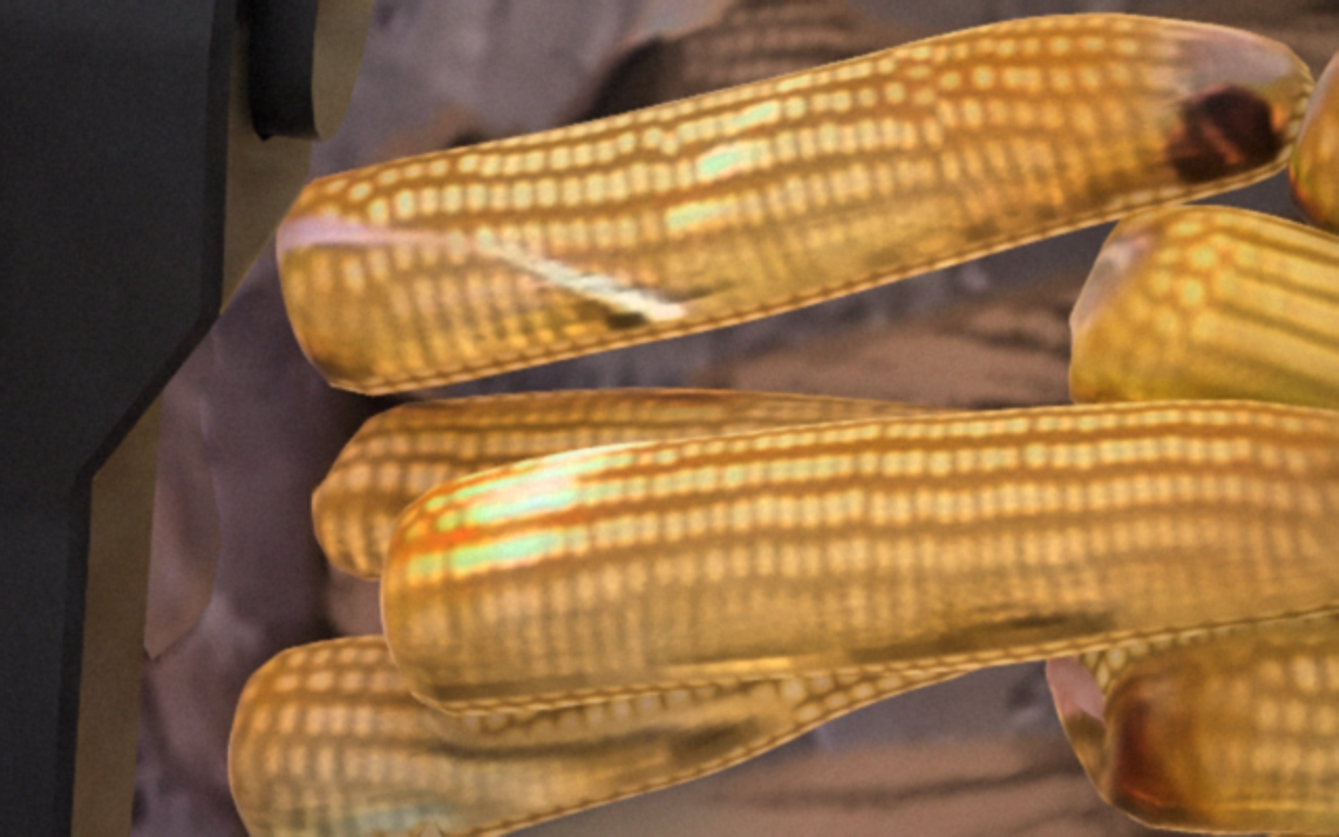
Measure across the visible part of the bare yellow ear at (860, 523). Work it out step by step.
True size ≈ 5.2 cm
Edges: (850, 420), (875, 675)
Apparent size = √((875 - 850)² + (675 - 420)²) = 256 px
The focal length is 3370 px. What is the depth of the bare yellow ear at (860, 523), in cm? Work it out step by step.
Distance = focal length × true size / apparent size = 3370 × 5.2 / 256 = 68.5 cm
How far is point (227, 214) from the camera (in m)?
0.375
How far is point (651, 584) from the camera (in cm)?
68.5
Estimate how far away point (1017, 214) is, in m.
0.722
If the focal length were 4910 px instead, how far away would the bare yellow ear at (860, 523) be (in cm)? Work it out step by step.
Distance = focal length × true size / apparent size = 4910 × 5.2 / 256 = 99.7 cm
